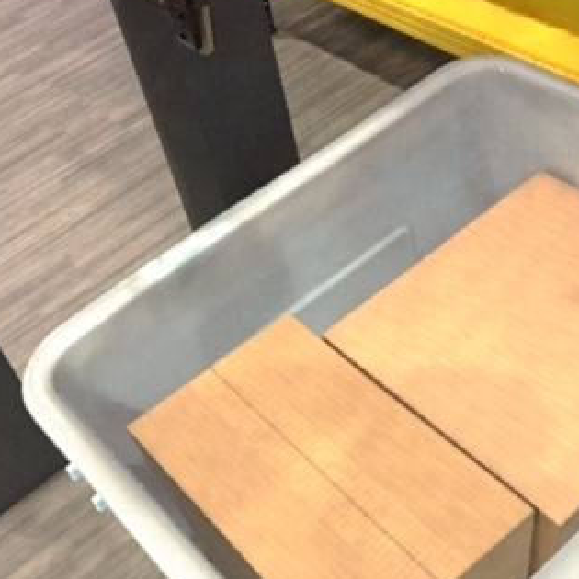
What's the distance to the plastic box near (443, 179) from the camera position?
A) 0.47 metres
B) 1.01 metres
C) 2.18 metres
B
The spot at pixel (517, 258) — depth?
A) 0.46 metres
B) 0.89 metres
B
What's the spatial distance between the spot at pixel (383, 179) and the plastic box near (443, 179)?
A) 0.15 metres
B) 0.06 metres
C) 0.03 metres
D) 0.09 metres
D
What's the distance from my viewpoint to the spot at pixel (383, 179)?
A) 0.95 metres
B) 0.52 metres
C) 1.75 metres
A
